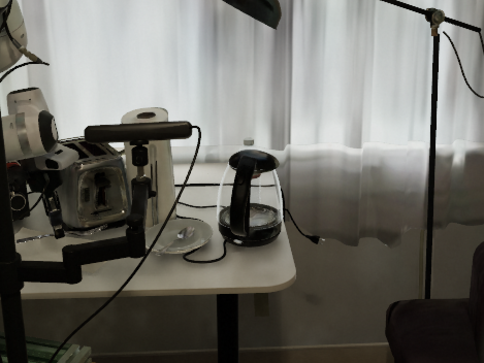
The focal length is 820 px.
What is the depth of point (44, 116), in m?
1.695
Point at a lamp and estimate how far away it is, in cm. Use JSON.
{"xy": [439, 19], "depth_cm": 229.1}
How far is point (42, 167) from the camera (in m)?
1.780
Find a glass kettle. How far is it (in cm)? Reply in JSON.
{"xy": [260, 189], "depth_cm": 193.0}
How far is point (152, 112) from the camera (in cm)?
203.9
